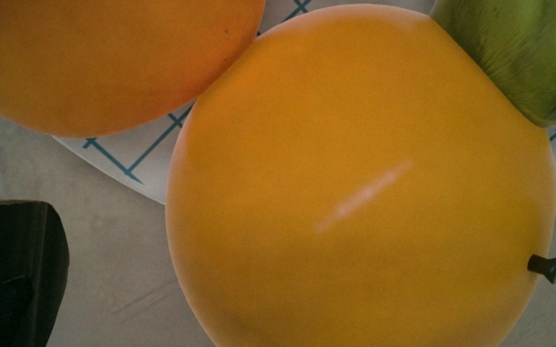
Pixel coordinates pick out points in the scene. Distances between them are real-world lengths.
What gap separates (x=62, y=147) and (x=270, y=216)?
0.309 feet

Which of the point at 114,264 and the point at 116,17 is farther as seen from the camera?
the point at 114,264

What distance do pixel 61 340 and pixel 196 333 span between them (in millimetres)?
47

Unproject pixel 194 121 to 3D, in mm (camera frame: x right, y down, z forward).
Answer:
(-14, -9, 80)

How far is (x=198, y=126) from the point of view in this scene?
0.256ft

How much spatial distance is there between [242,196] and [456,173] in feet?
0.10

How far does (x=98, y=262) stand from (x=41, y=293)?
0.09 meters

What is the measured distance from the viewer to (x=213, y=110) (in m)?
0.08

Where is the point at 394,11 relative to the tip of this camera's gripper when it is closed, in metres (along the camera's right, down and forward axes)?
(0.012, -0.039, 0.004)

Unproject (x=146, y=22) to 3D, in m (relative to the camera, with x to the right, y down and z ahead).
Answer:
(-0.018, -0.020, 0.063)

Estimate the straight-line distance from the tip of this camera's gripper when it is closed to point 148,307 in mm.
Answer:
108

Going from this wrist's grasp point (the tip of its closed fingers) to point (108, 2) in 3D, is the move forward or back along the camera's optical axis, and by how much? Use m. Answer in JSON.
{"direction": "back", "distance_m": 0.017}

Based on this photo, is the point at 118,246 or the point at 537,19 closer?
the point at 537,19

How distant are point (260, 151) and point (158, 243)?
96 millimetres

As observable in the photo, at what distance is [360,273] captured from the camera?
6.2cm

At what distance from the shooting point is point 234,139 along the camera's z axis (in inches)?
2.76

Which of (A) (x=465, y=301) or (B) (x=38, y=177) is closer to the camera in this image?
(A) (x=465, y=301)

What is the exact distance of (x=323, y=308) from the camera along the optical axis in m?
0.06

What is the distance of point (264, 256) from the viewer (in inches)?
2.60

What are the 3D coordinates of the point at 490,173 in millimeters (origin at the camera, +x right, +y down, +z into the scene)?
(29, 0, 64)

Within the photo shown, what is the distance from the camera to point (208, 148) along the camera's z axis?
0.241ft

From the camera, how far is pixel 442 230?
0.203 ft

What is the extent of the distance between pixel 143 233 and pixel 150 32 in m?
0.10

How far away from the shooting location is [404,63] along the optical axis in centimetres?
6.8

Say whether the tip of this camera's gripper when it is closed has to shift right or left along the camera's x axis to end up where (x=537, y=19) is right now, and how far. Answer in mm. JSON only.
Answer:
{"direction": "right", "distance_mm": 29}
